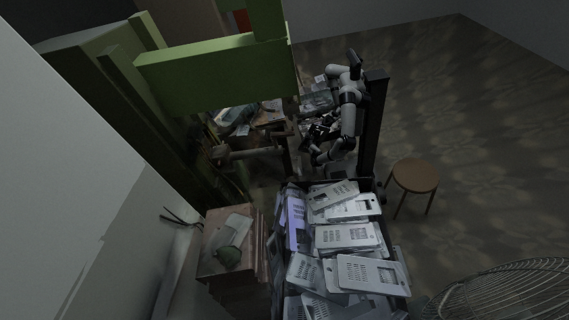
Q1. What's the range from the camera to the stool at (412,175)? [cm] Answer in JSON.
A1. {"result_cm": 170.2}

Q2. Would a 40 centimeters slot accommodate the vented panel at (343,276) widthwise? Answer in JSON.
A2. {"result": true}

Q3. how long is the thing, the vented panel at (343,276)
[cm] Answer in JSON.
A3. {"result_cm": 27.8}

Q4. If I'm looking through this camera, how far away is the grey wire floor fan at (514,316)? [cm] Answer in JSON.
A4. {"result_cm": 79.3}

